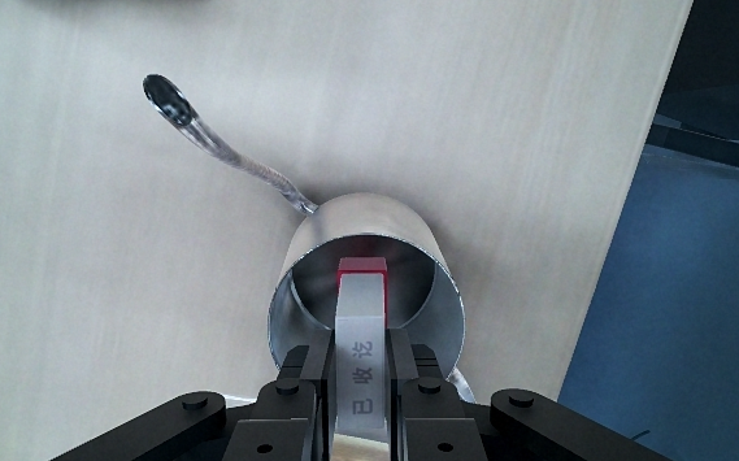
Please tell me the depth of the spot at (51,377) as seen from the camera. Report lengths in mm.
249mm
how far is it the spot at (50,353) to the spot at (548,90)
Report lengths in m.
0.262m
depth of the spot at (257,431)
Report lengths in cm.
8.6cm
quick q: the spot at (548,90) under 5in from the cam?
No
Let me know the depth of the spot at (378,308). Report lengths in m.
0.147m
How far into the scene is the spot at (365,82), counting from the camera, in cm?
22.8cm
